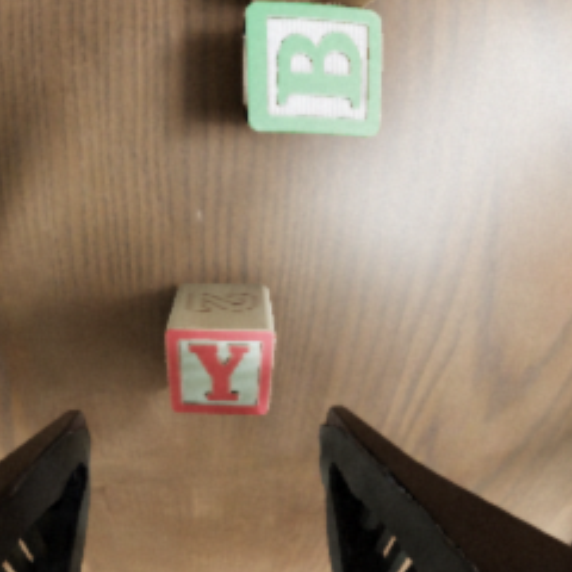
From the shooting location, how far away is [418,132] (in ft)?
0.40

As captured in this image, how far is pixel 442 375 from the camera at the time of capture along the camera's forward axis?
0.534 ft

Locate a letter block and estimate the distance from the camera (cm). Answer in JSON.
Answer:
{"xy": [330, 77], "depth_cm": 8.7}

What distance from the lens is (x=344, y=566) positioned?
0.07m

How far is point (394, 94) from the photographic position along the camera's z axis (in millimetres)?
118

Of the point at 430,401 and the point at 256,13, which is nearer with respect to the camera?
the point at 256,13

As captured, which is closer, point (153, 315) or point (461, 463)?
point (153, 315)

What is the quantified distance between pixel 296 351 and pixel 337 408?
0.06 metres

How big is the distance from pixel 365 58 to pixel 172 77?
0.182 ft

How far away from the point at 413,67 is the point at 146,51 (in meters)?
0.08

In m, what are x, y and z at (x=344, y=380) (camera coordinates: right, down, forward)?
(0.023, 0.035, 0.159)

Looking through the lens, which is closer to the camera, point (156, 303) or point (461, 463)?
point (156, 303)

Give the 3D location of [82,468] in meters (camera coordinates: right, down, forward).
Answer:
(-0.044, 0.040, 0.078)

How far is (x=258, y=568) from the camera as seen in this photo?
0.21m

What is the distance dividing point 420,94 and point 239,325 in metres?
0.09

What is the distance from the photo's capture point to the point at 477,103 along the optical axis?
0.396 feet

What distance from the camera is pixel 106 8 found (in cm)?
9.7

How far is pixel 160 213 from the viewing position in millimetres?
125
